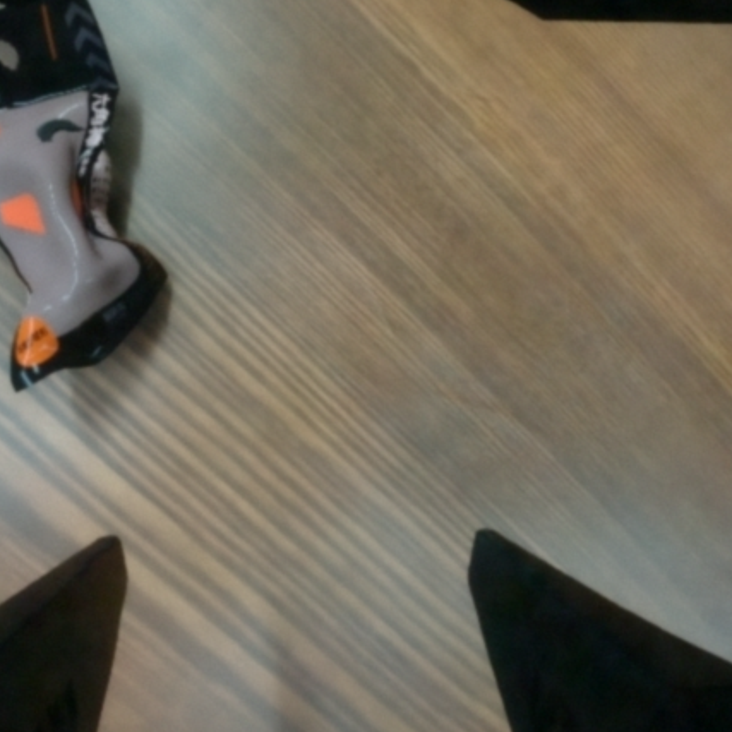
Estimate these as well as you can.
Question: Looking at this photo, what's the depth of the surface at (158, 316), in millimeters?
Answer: 192

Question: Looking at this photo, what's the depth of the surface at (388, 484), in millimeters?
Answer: 217

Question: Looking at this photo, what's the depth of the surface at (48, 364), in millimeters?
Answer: 154

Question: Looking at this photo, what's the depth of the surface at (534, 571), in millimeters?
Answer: 85

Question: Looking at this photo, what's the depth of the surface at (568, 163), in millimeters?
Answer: 227

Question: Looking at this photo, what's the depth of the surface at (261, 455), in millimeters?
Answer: 204

